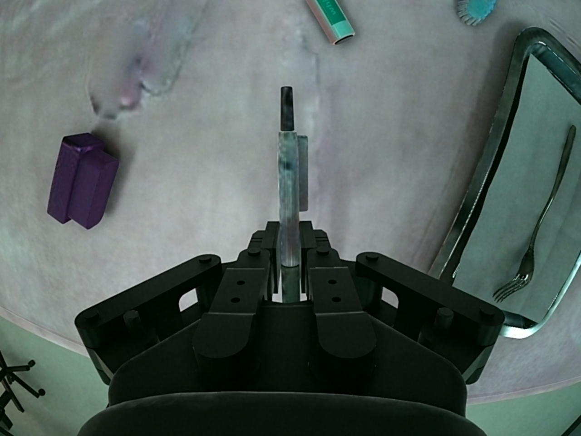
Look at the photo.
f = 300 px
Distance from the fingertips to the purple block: 15 cm.
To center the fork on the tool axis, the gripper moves 20 cm right and 5 cm down.
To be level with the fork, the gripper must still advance 4 cm.
